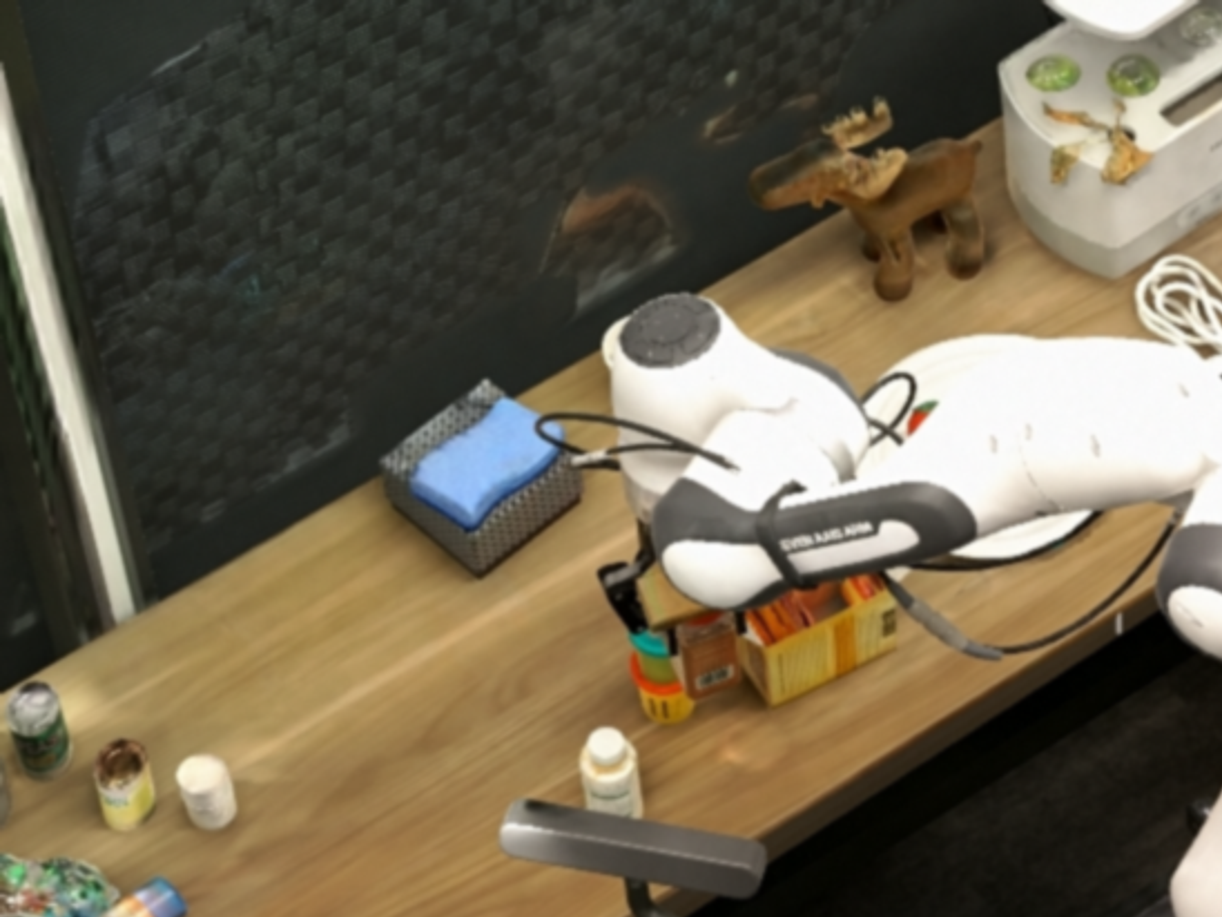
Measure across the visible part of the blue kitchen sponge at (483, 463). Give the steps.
Physical size ≈ 6.4 cm
Edges: (458, 435), (511, 495)
Apparent size = sqrt((511 - 458)^2 + (495 - 435)^2) = 80 px
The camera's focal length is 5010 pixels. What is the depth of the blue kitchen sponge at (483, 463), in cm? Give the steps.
Depth = focal length * physical size / apparent size = 5010 * 6.4 / 80 = 400.8 cm
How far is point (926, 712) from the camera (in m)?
3.779
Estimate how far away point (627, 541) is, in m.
3.893
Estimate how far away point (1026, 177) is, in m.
3.998
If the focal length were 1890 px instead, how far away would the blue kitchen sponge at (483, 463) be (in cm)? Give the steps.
Depth = focal length * physical size / apparent size = 1890 * 6.4 / 80 = 151.2 cm
